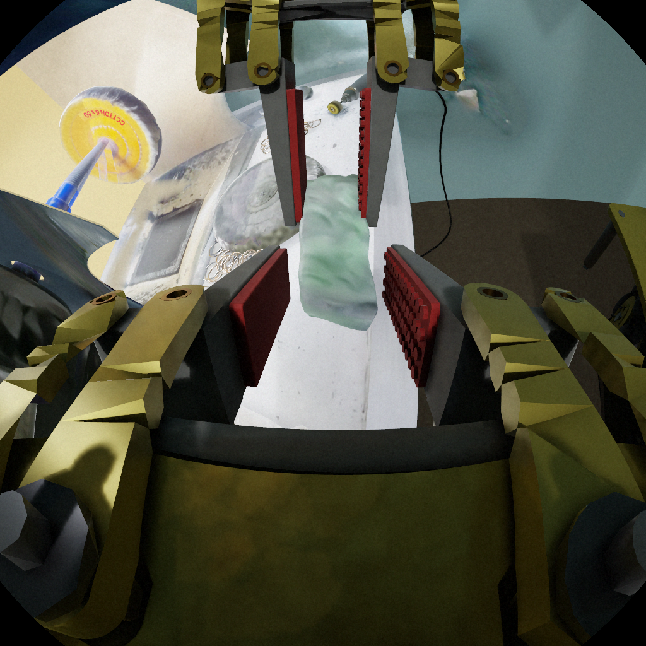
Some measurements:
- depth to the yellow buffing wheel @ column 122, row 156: 25.1 cm
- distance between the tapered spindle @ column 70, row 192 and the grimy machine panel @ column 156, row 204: 28.6 cm
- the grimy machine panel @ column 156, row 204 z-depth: 45.1 cm
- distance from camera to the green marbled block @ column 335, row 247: 10.8 cm
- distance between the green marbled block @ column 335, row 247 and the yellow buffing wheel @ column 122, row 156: 34.4 cm
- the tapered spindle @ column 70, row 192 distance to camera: 18.8 cm
